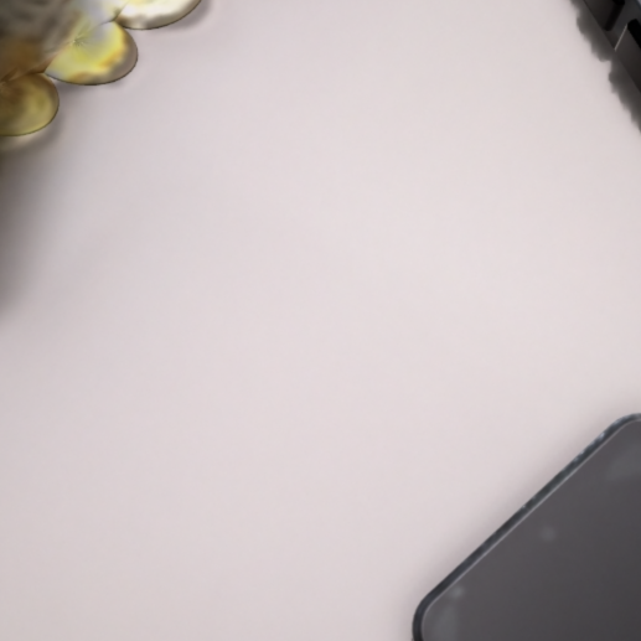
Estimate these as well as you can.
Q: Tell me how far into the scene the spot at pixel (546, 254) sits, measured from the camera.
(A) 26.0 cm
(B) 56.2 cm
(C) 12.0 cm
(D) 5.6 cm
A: A
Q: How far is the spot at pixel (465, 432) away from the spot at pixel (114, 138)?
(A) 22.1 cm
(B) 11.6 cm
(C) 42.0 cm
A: B
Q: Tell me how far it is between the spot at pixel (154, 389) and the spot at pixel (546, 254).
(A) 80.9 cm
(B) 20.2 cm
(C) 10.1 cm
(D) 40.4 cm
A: C
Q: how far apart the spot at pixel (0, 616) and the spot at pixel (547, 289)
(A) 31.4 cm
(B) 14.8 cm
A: B
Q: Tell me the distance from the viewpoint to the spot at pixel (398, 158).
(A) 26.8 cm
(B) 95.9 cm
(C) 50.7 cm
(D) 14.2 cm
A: A
